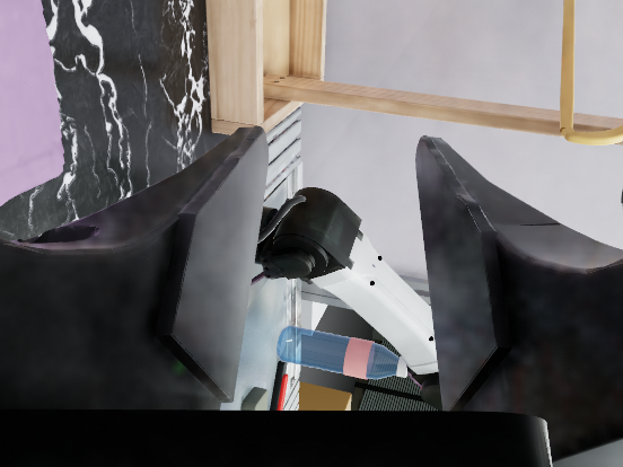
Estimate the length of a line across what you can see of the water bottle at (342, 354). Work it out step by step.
Physical size ≈ 5.8 cm
Opposite edges: (339, 373), (346, 336)
Apparent size = √((346 - 339)² + (373 - 336)²) = 38 px
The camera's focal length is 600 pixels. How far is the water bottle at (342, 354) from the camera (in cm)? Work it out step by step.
Distance from the camera = focal length × physical size / apparent size = 600 × 5.8 / 38 = 91.6 cm
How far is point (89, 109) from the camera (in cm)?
44.4
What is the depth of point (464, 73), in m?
0.867
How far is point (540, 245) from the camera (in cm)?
7.9
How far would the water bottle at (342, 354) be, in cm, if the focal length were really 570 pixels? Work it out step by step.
Distance from the camera = focal length × physical size / apparent size = 570 × 5.8 / 38 = 87.0 cm
